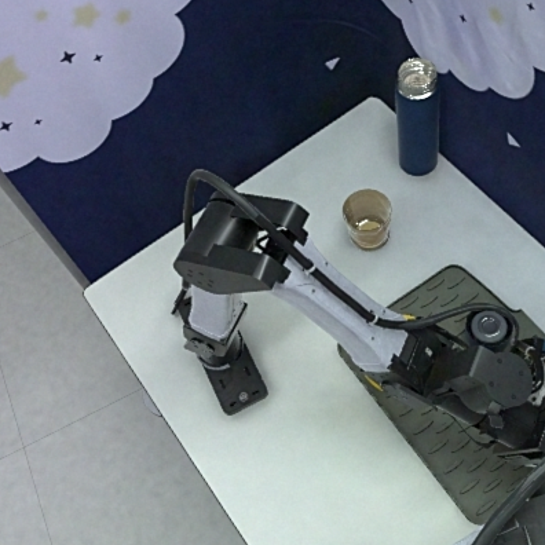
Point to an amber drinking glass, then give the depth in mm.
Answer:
(372, 231), 1158 mm

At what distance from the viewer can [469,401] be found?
2.734 feet

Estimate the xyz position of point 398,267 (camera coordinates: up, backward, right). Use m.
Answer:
(0.008, -1.201, 0.193)

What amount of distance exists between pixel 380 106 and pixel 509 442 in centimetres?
67.5

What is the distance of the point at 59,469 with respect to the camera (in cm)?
192.8

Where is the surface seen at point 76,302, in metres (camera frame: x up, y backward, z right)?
(-0.078, -2.144, -0.525)

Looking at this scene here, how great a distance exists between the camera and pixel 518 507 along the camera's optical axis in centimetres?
48.2

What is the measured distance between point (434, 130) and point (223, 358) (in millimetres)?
463

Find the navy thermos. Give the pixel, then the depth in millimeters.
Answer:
(410, 112), 1133 millimeters

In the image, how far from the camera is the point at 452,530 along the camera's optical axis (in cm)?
101.2

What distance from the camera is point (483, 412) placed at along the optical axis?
839 mm

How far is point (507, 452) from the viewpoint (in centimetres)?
90.5

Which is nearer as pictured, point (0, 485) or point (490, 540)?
point (490, 540)

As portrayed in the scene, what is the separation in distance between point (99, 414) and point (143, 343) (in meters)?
0.835

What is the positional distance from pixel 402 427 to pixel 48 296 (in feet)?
4.412

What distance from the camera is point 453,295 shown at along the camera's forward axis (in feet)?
3.803

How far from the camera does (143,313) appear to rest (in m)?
1.238

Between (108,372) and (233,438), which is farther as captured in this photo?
(108,372)

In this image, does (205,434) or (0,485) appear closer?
(205,434)
